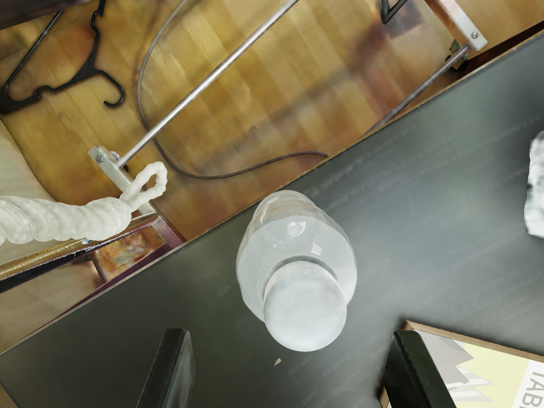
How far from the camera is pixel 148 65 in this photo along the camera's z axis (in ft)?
2.378

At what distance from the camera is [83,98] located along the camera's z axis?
2.409 ft

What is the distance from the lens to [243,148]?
0.744 m

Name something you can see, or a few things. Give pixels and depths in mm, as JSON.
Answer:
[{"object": "white rope", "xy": [94, 225], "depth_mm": 119}, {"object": "hanger", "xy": [7, 103], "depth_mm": 733}]

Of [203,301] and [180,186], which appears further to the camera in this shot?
[180,186]

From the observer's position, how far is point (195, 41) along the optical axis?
718mm

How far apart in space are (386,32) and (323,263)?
759 mm

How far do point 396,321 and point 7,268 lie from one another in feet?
1.214

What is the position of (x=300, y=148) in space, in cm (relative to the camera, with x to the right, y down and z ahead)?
(6.8, -13.3, 74.3)

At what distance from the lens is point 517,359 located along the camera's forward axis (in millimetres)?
297

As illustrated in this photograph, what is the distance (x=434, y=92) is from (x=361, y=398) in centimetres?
67.5

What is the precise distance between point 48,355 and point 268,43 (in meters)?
0.692

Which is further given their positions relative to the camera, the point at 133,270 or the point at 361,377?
the point at 133,270

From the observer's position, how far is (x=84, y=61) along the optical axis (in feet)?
2.379

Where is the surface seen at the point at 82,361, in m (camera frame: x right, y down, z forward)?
(-0.196, 0.163, 0.322)

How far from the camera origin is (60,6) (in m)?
0.638

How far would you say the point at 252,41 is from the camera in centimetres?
60.7

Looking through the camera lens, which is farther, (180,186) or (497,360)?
(180,186)
